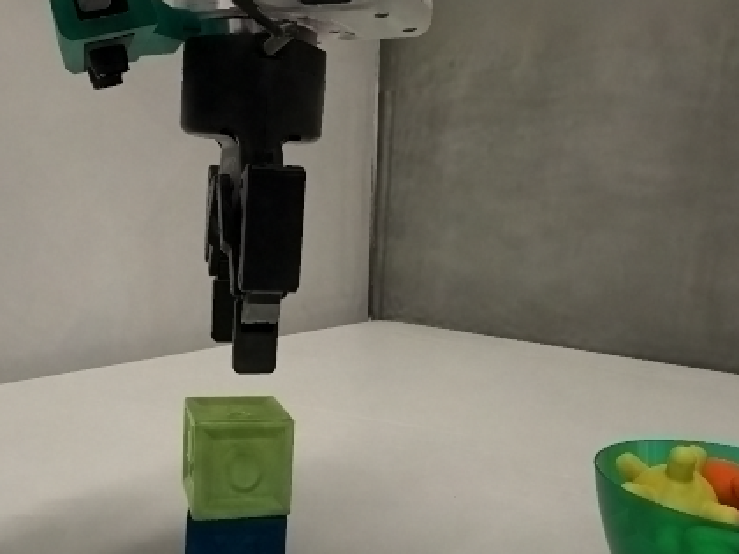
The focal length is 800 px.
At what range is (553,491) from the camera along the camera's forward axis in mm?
658

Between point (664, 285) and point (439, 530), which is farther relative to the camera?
point (664, 285)

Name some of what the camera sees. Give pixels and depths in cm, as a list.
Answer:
- yellow-green block (240,454): 42.1 cm

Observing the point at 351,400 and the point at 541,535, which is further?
the point at 351,400

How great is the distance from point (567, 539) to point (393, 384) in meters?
0.457

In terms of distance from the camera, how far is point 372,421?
0.830 m

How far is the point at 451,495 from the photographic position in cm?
63.3

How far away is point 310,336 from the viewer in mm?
1309

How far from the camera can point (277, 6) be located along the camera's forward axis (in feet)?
1.229

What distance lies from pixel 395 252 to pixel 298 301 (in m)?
0.275

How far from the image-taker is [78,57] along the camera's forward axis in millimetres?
379

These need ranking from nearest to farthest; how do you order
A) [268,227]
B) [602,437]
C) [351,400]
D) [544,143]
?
[268,227]
[602,437]
[351,400]
[544,143]

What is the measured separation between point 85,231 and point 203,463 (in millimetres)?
621

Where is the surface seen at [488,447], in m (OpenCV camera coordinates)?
(0.112, 0.162, 0.766)

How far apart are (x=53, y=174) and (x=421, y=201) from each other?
743 mm

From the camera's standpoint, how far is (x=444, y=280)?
1478mm

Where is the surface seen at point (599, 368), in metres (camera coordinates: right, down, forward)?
(0.336, 0.135, 1.196)

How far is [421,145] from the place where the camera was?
149.1cm
